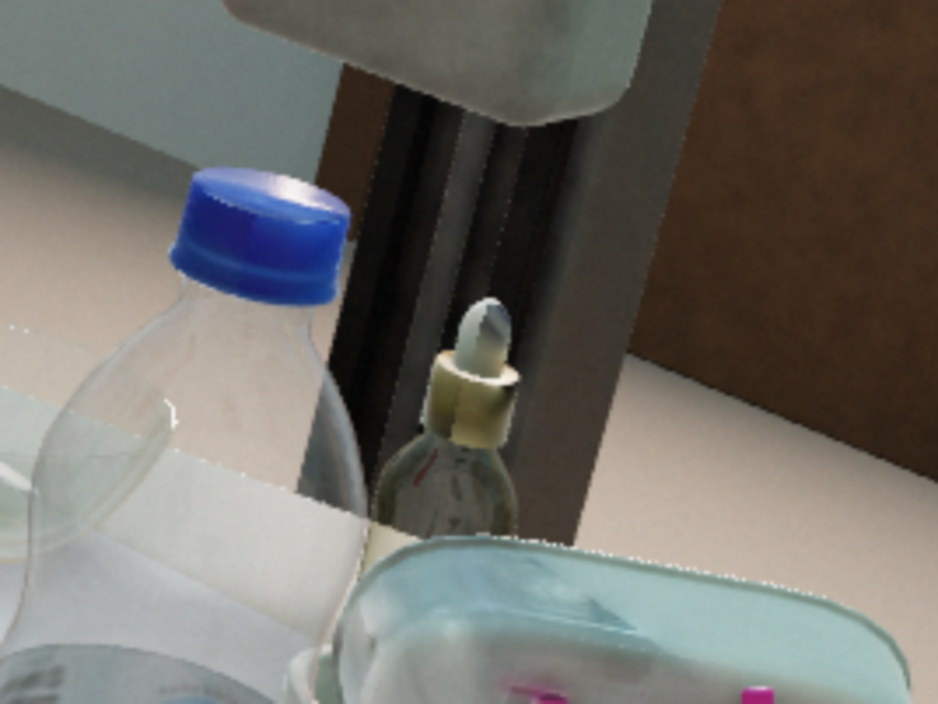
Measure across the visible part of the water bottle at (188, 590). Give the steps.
Physical span ≈ 6.0 cm
Endpoints: (28, 555), (332, 623)
Apparent span = √((332 - 28)² + (623 - 555)²) = 312 px
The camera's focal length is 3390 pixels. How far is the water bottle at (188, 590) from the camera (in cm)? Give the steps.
Distance = focal length × physical span / apparent span = 3390 × 6.0 / 312 = 65.2 cm
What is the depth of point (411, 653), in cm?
79.7
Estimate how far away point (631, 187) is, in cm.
150.8
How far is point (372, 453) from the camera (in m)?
1.542
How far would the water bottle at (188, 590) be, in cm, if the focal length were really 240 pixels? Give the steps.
Distance = focal length × physical span / apparent span = 240 × 6.0 / 312 = 4.6 cm
